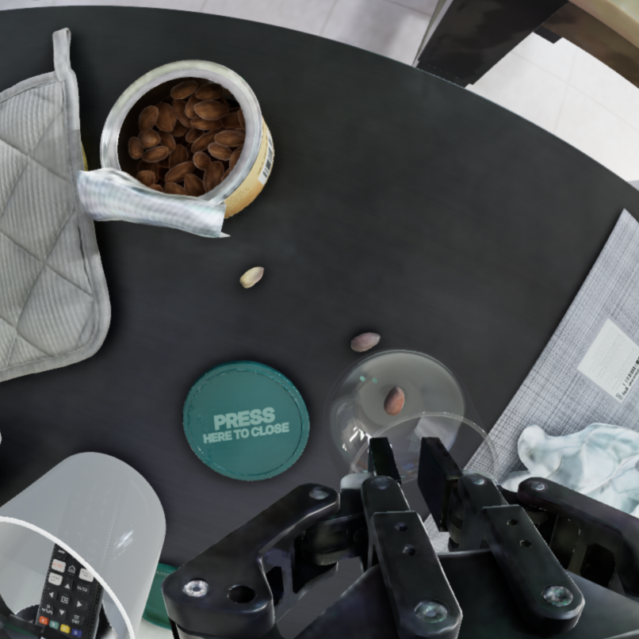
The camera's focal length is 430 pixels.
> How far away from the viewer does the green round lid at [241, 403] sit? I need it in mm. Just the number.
277
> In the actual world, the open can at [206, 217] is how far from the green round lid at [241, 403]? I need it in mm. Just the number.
132
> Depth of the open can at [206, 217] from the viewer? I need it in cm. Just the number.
19.4
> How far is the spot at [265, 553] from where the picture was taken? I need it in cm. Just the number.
8.6
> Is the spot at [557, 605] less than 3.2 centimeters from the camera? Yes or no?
no
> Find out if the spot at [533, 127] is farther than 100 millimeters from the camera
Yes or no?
yes
